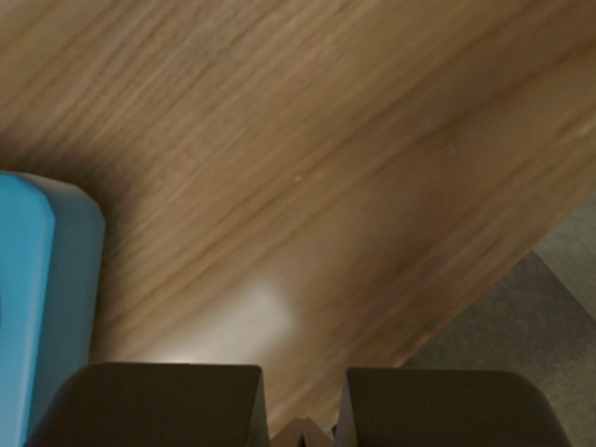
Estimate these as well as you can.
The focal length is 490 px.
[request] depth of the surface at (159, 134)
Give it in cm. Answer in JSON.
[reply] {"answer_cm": 20.0}
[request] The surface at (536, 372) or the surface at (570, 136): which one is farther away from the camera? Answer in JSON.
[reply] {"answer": "surface at (536, 372)"}
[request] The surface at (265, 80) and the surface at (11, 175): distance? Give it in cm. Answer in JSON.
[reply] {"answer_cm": 9.9}
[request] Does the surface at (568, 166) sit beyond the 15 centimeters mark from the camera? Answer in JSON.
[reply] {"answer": true}
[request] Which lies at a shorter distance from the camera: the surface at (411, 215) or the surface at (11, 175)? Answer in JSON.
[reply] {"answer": "surface at (11, 175)"}
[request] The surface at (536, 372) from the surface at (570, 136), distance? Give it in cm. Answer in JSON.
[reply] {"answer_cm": 102.4}
